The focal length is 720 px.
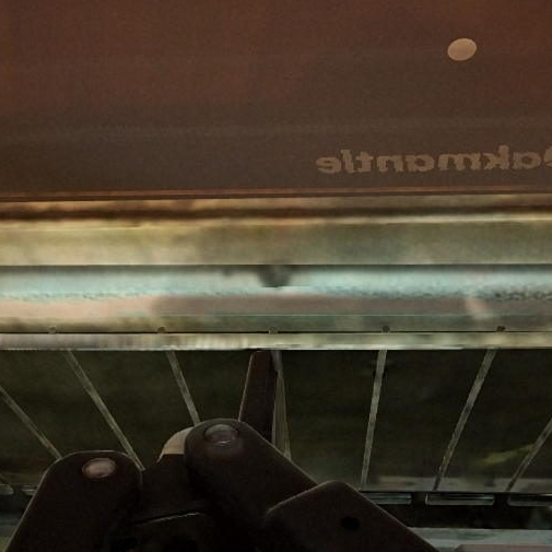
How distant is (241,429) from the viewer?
0.372 feet

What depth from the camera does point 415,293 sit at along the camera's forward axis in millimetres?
120

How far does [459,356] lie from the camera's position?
160 millimetres

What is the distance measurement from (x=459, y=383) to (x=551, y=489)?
0.249ft

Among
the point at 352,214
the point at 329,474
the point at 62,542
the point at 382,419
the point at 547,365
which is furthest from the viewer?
the point at 329,474

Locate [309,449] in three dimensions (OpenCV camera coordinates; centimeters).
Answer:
(1.0, 4.9, 20.3)

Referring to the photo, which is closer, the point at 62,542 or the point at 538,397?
the point at 62,542

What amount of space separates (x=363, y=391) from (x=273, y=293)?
0.062 metres

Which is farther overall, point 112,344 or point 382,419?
point 382,419

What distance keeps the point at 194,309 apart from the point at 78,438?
96 millimetres

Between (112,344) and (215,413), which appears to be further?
(215,413)

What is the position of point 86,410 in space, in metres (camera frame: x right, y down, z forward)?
(-0.049, 0.035, 0.189)

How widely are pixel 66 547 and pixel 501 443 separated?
0.136 m

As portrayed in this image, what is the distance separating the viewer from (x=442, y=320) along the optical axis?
0.420ft

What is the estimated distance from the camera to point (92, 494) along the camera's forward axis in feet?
0.331

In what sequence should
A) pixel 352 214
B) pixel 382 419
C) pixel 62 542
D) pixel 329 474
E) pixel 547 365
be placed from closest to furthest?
pixel 62 542
pixel 352 214
pixel 547 365
pixel 382 419
pixel 329 474

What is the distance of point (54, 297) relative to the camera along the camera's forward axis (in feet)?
0.414

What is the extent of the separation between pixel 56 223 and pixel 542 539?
0.493 ft

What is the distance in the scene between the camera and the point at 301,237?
118 mm

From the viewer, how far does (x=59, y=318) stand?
133 millimetres

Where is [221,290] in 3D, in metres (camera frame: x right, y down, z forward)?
(-0.009, 0.002, 0.123)

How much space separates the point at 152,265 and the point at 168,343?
0.61 inches

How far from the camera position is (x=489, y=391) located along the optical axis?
0.172m
